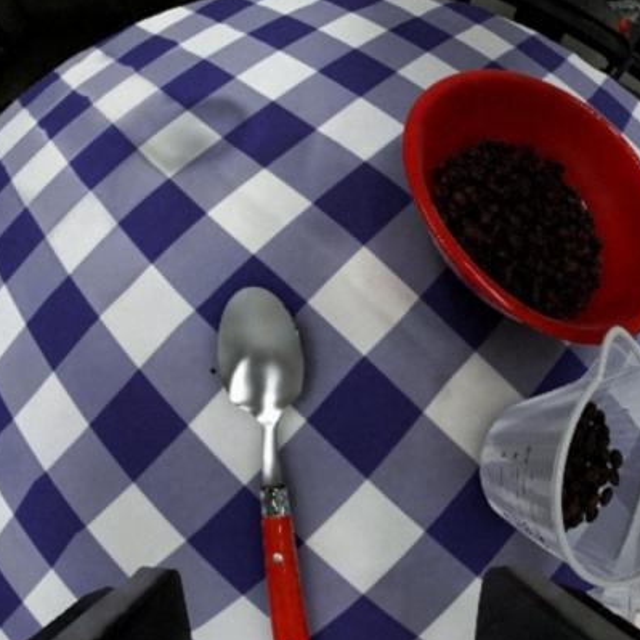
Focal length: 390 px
How long would a straight line from the spoon located at (270, 366) to the red bowl located at (486, 111) be? Tell me briefly.
It's about 19.2 cm.

What distance is there between the spot at (371, 24) and the spot at (515, 188)? Tell me briefly.
Estimated: 19.8 cm.

distance from the spot at (215, 167) to the spot at (522, 85)? Tell me briefly.
Roughly 19.0 cm in a straight line.

Tell me: the spot at (215, 575) or the red bowl located at (486, 111), which is nearer the camera? Tell me briefly.
I'd say the spot at (215, 575).

Which of these is closer to the viewer: the spoon located at (270, 366) or the spot at (371, 24)? Tell me briefly.
That's the spoon located at (270, 366).

Estimate how far from the lens the spot at (215, 167) is. Tell me briefly.
22.1 cm, roughly.

What's the spatial distance between the spot at (615, 44) and the spot at (616, 149)? Tell me briefly.
The distance is about 27.5 cm.

